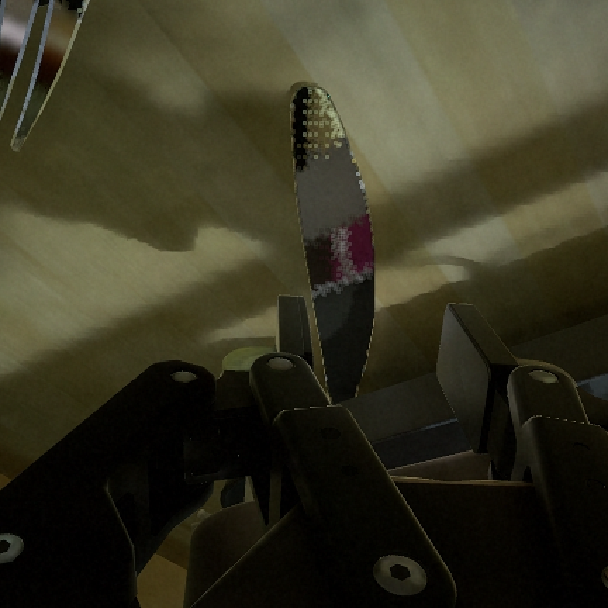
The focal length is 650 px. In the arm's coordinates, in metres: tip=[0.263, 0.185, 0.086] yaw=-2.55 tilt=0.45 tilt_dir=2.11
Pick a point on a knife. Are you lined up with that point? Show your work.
Knife: pixel (320, 140)
Where the gripper would land: (364, 236)
Gap right in the image: about -0.017 m
Gap up in the image: about 0.033 m
Image right, in the arm's axes = (cos(yaw), sin(yaw)) = (cos(-2.55), sin(-2.55)) = (-0.830, -0.558)
Image up, in the arm's axes = (-sin(yaw), cos(yaw)) = (0.558, -0.830)
Move = gap right * image right + gap up * image up = -0.017 * (-0.830, -0.558) + 0.033 * (0.558, -0.830) = (0.033, -0.018) m
New position = tip + move = (0.263, 0.185) + (0.033, -0.018) = (0.296, 0.167) m
Distance to move = sqrt(0.033^2 + (-0.018)^2) = 0.038 m
Lined up (within 0.02 m)? 0.038 >= 0.02, so no
